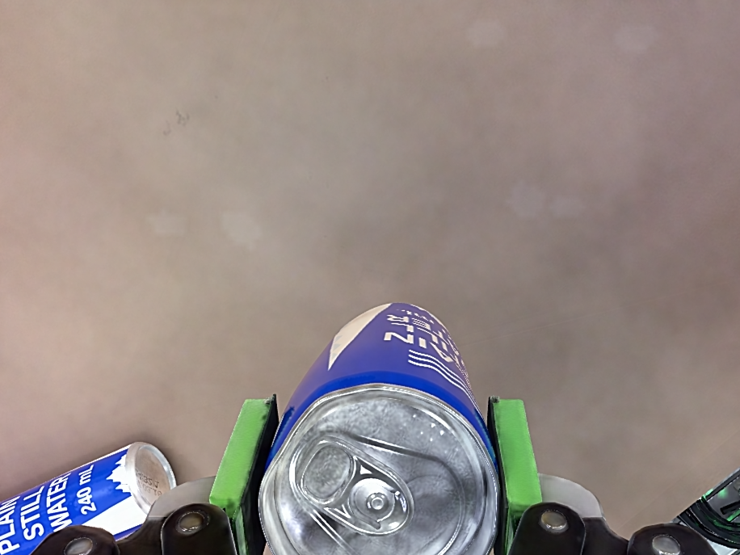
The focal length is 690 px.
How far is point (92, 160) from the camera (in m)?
0.431
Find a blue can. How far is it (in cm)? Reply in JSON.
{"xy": [355, 540], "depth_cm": 13.9}
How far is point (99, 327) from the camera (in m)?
0.448
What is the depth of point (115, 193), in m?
0.435
